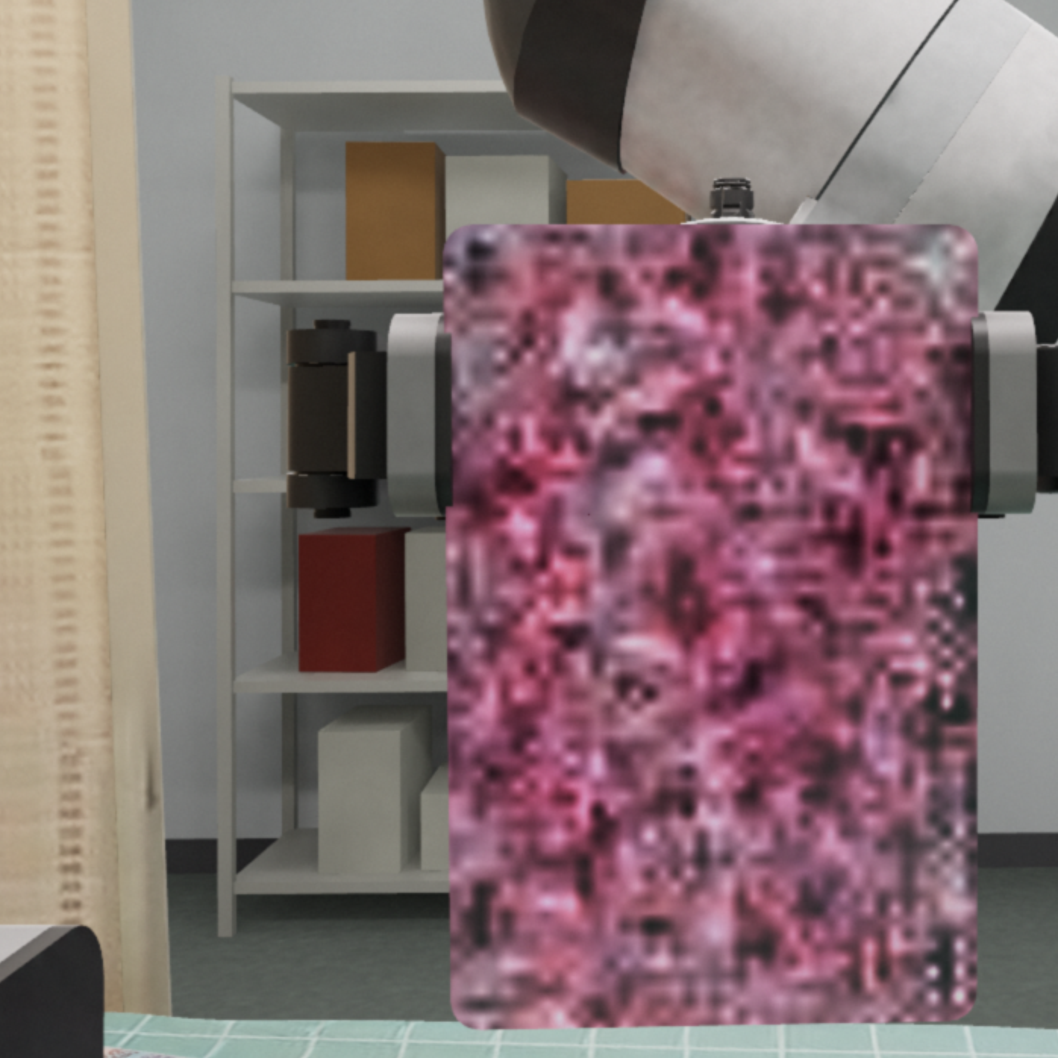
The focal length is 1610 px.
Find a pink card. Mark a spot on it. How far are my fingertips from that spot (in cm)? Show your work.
Where the fingertips would meet: pixel (678, 1054), depth ≈ 11.1 cm
Pink card: pixel (640, 772), depth ≈ 17.3 cm
Forward = object depth - fingertip depth = 17.3 - 11.1 = 6.2 cm
Right of the fingertips ≈ -0.8 cm
Down from the fingertips ≈ -0.5 cm
Total distance = √(forward² + right² + down²) = √(6.2² + (-0.8)² + (-0.5)²) = 6.3 cm
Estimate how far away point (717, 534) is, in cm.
17.2
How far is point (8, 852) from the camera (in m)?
0.98
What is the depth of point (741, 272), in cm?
17.1
